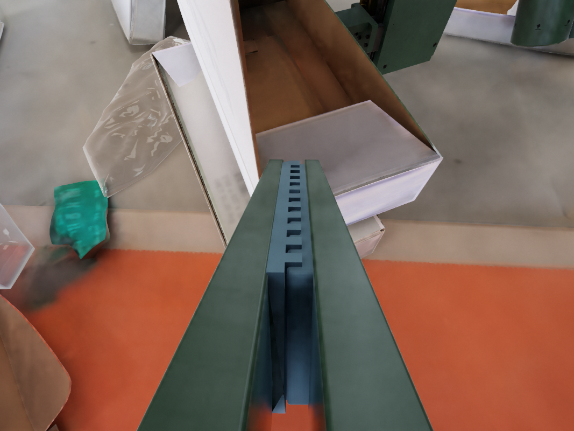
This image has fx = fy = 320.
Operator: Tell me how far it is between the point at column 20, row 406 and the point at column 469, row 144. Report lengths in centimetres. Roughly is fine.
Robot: 43 cm
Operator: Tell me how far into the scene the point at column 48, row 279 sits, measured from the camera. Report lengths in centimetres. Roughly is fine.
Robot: 27 cm
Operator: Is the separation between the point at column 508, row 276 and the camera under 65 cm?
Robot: yep
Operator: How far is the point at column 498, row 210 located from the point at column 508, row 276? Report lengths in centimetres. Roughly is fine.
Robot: 6 cm
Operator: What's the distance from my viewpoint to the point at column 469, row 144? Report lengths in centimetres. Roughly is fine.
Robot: 33 cm
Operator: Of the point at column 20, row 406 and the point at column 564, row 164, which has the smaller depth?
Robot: the point at column 20, row 406
